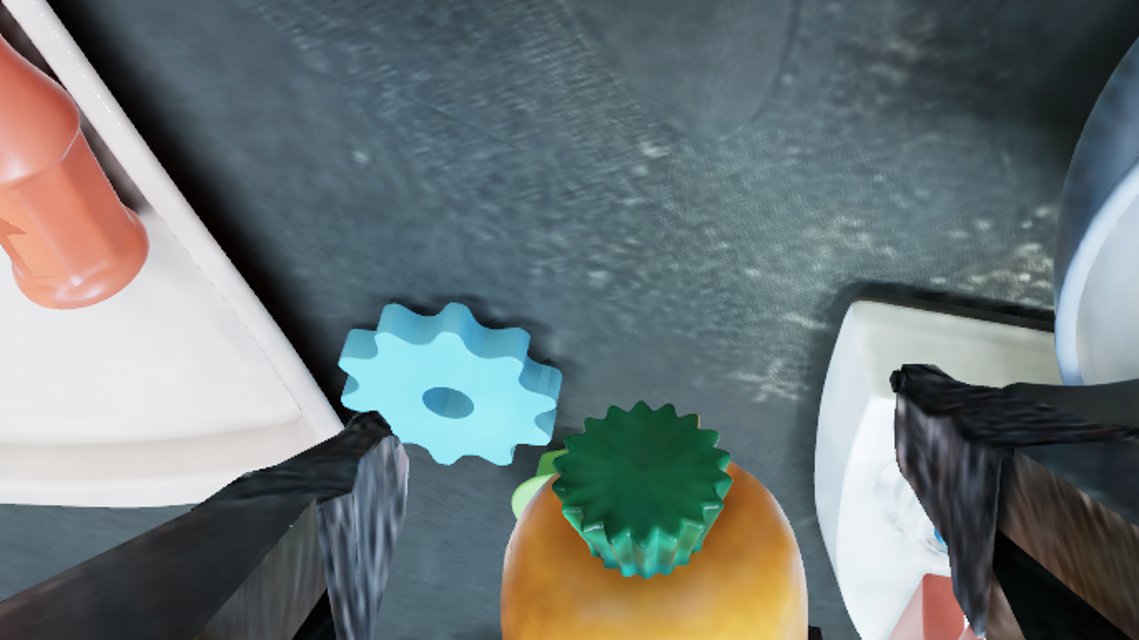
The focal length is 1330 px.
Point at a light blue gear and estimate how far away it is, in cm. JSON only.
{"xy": [421, 374], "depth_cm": 31.1}
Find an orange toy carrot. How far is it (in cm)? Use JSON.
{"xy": [645, 552], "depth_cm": 12.6}
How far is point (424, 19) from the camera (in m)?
0.241
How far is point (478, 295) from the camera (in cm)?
30.1
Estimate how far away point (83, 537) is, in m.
0.422
